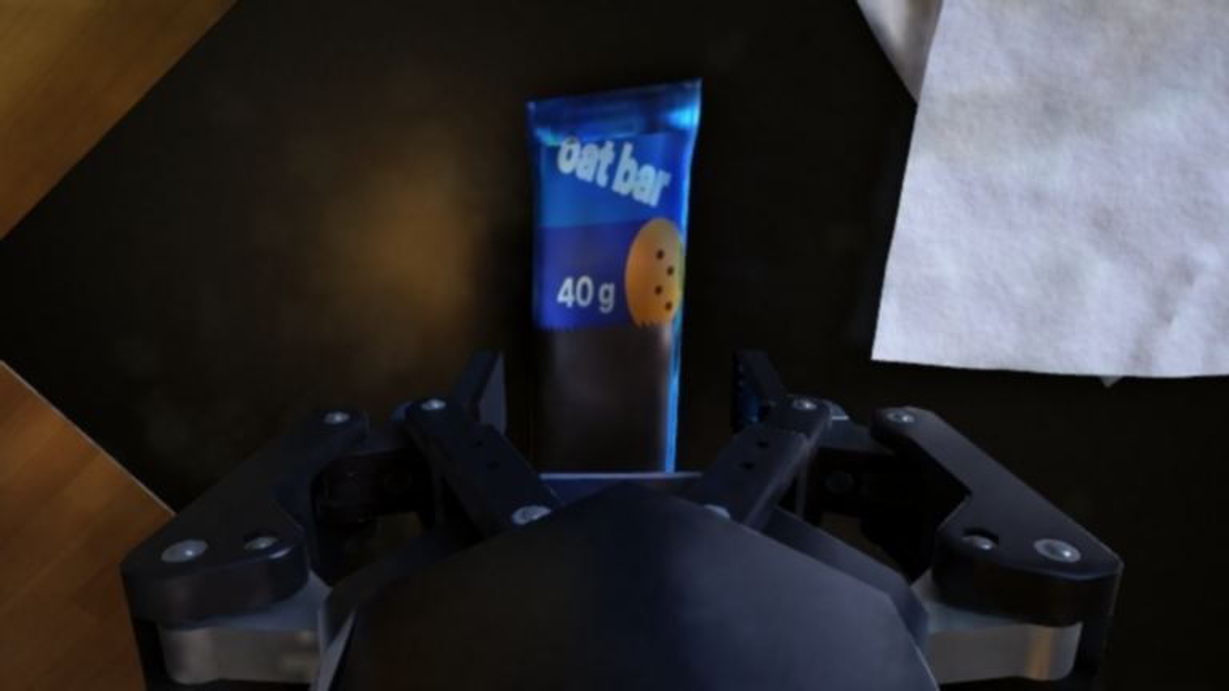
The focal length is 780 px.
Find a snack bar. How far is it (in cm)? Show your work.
Location: (607, 151)
Edge pixels: (533, 277), (683, 275)
Apparent span = √((683 - 533)² + (277 - 275)²) = 150 px
True span ≈ 4.1 cm
Depth = focal length · true span / apparent span = 780 · 4.1 / 150 = 21.3 cm
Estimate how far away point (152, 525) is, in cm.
109.3
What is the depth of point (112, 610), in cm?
113.7
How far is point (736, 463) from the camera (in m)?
0.13
